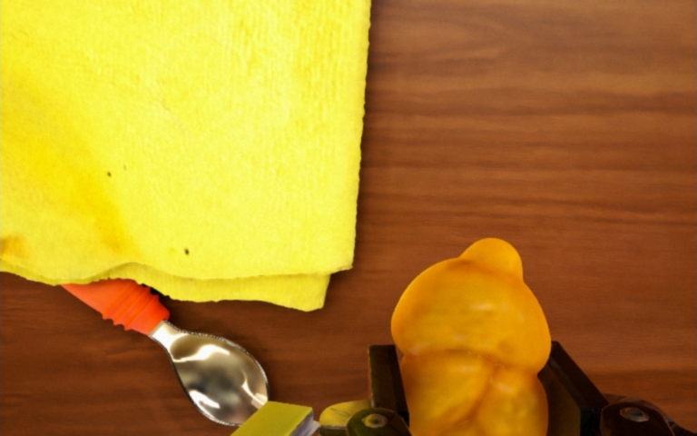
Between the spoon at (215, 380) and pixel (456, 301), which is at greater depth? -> the spoon at (215, 380)
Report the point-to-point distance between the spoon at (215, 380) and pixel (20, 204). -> 3.7 inches
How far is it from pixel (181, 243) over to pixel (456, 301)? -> 4.0 inches
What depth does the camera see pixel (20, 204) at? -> 7.4 inches
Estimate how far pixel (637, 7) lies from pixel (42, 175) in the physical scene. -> 8.1 inches
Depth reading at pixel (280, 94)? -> 8.0 inches
